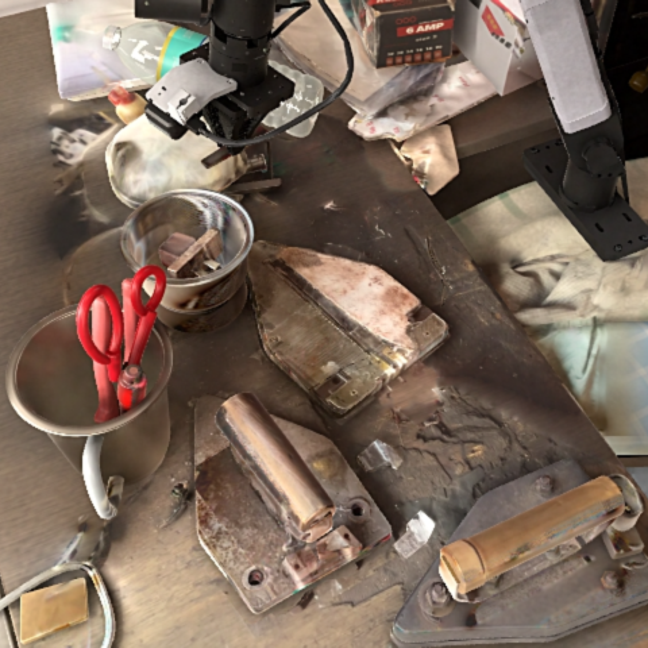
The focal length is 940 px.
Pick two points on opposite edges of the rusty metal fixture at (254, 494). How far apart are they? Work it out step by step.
Real size ≈ 15.5 cm
Edges: (197, 534), (331, 441)
Apparent size = √((331 - 197)² + (534 - 441)²) = 163 px
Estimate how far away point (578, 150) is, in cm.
104.5
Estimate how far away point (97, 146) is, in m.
1.204
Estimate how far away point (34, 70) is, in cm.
129.3
